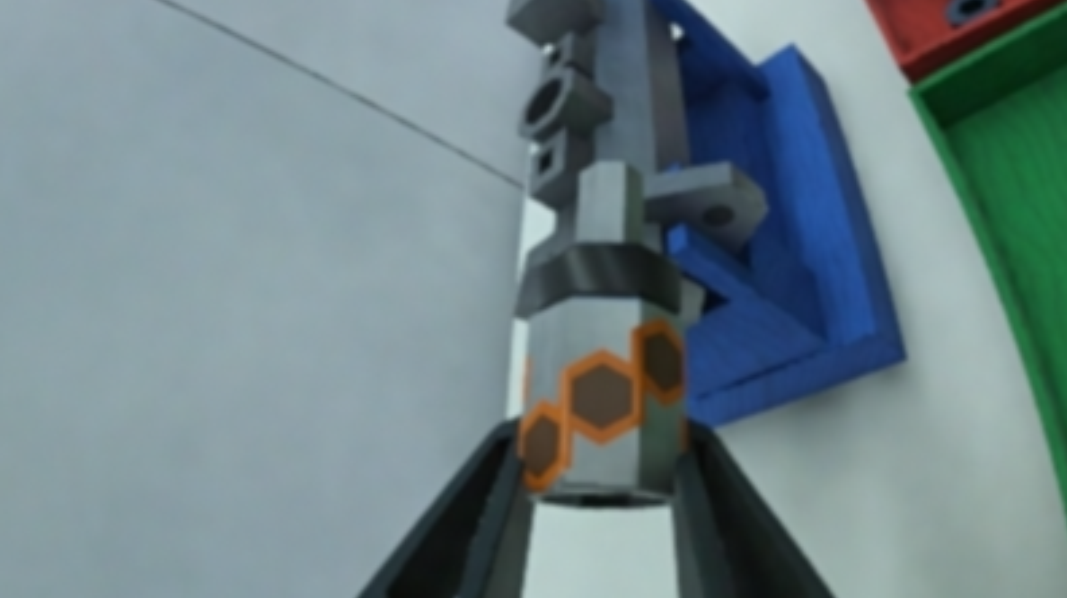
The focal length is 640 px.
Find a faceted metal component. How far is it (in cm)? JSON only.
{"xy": [580, 456], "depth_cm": 9.0}
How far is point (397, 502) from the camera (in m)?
0.326
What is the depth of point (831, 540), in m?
0.218
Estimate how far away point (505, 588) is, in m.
0.078
